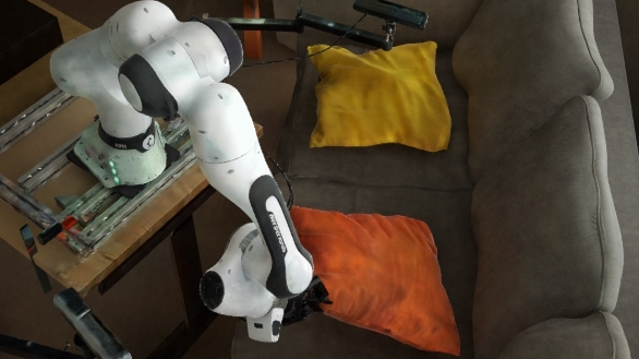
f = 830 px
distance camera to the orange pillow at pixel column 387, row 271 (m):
1.88
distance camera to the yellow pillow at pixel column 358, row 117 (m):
2.32
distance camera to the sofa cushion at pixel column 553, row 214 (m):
1.77
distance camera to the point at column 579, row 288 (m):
1.64
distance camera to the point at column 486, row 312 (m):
1.90
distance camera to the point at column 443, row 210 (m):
2.27
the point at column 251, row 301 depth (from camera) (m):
1.56
